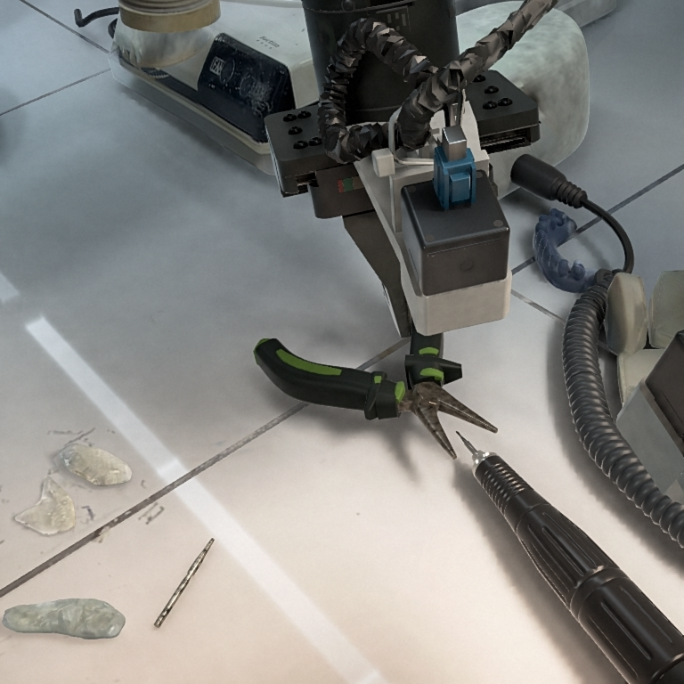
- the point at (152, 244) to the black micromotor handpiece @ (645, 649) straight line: 14in
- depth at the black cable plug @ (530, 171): 21in
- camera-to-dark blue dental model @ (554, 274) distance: 19in
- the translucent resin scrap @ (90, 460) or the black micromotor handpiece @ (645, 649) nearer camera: The black micromotor handpiece
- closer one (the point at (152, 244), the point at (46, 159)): The point at (152, 244)
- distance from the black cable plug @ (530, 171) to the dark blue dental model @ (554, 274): 3in
